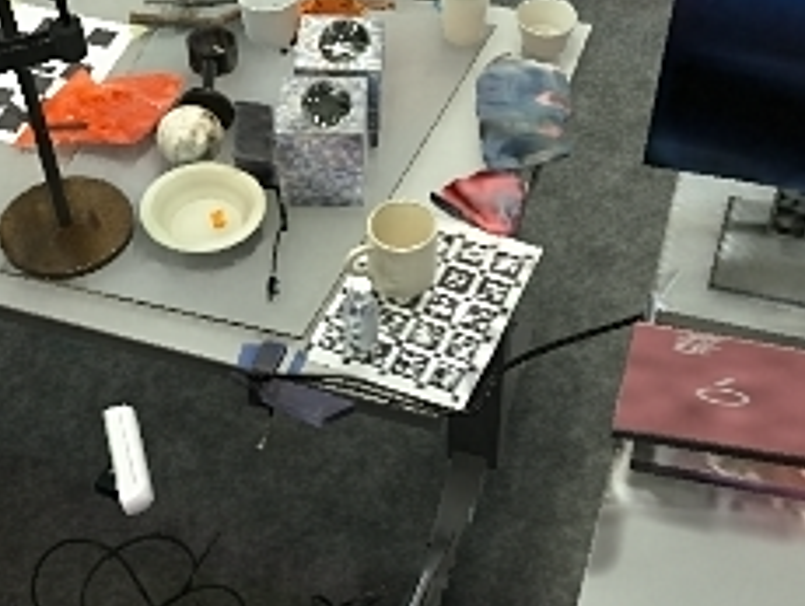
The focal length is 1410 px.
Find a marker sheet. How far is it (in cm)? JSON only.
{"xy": [456, 306], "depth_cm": 173.6}
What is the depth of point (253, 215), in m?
1.776
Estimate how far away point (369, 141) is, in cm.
190.8
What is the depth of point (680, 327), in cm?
169.6
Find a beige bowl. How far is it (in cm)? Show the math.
Pixel: (176, 218)
Opposite edges: (140, 206), (265, 206)
Size in pixels = 265 − 140 = 125 px
Actual size ≈ 15.7 cm
Depth = focal length × actual size ÷ size in pixels = 1410 × 15.7 ÷ 125 = 177.1 cm
